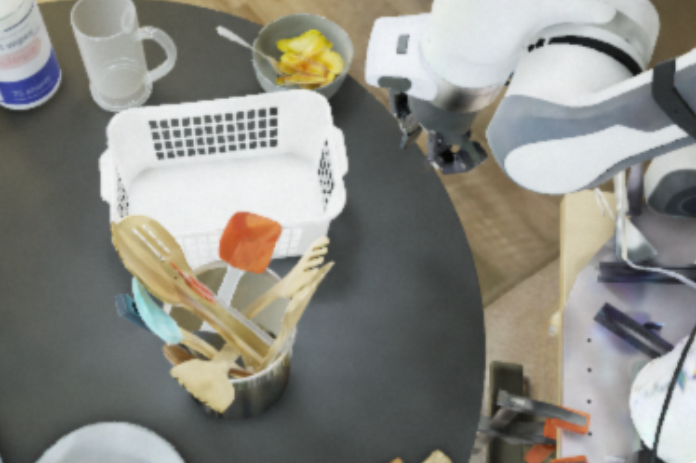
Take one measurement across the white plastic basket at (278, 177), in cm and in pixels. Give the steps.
Physical span ~ 30.1 cm
Opposite edges: (100, 195), (347, 166)
Span in pixels = sqrt((347 - 100)**2 + (195 - 166)**2) = 249 px
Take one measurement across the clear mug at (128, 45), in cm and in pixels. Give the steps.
Physical span ~ 12.0 cm
Opposite edges: (82, 59), (167, 34)
Span in pixels = sqrt((167 - 82)**2 + (59 - 34)**2) = 89 px
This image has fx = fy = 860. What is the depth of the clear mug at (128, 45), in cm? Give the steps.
Distance from the camera = focal length * physical span / span in pixels = 860 * 12.0 / 89 = 116.0 cm
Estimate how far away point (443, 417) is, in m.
1.017
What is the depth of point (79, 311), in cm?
109.9
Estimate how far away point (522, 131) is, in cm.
65.5
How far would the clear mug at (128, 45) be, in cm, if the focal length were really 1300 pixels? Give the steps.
Distance from the camera = focal length * physical span / span in pixels = 1300 * 12.0 / 89 = 175.3 cm
